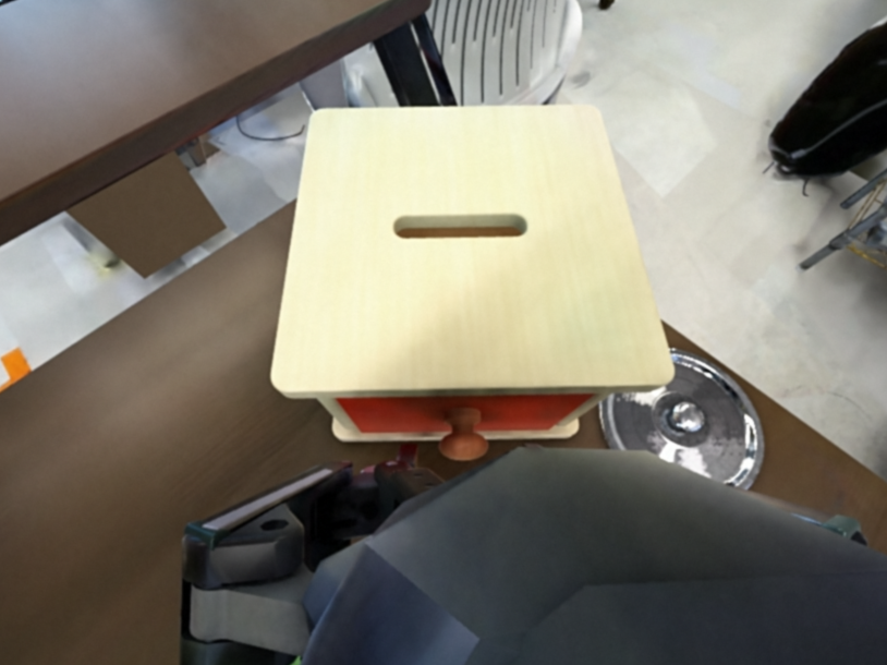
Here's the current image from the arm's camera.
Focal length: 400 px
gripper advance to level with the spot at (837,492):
4.9 centimetres
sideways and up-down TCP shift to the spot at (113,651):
17.7 centimetres to the left, 9.8 centimetres down
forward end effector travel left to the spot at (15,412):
6.9 centimetres
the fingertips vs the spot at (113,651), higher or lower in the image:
Higher
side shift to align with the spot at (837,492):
21.7 centimetres to the right
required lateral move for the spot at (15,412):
Left
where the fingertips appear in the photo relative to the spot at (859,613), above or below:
Above
